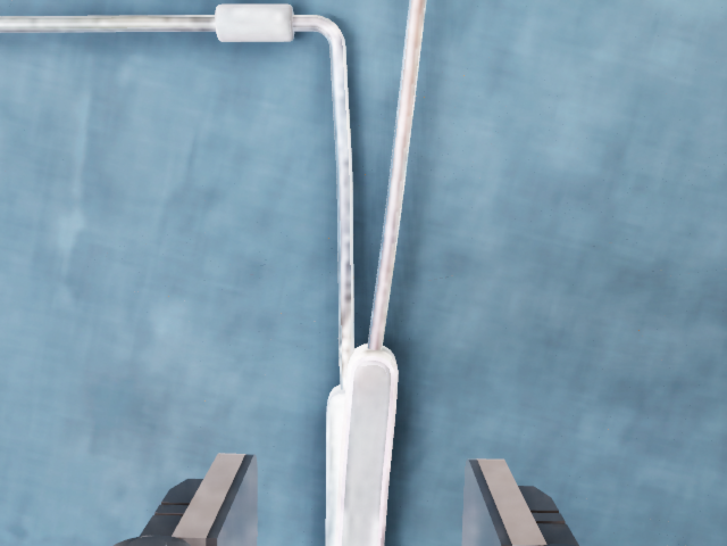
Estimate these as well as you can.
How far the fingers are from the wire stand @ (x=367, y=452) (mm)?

about 58 millimeters

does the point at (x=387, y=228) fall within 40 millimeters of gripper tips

no

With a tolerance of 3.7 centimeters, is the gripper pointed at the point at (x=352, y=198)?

no

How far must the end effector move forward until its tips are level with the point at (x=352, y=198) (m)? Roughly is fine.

about 0.07 meters

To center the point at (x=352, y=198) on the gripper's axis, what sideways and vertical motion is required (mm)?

3 millimeters left, 55 millimeters up

